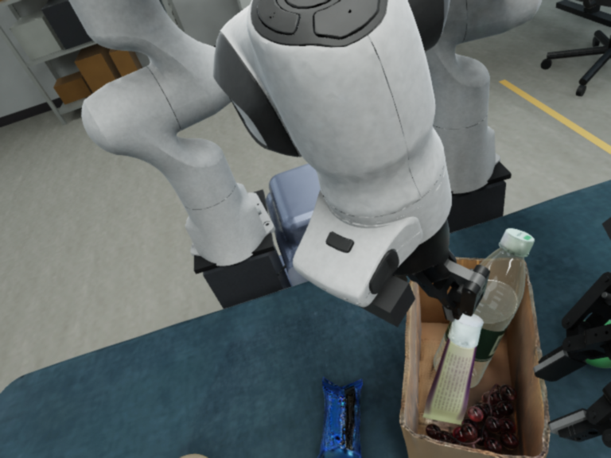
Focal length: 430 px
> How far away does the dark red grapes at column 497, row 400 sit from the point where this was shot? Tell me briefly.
21.7 inches from the camera.
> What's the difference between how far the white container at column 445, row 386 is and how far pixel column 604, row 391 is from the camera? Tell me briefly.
8.9 inches farther.
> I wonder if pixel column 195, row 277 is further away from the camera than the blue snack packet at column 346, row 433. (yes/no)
Yes.
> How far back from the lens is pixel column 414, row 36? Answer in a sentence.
The depth is 8.3 inches.
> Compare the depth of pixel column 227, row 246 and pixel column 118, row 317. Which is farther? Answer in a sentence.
Pixel column 118, row 317 is further away.
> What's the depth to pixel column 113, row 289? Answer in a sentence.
It's about 80.2 inches away.
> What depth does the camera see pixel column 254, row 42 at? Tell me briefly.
Roughly 8.4 inches.
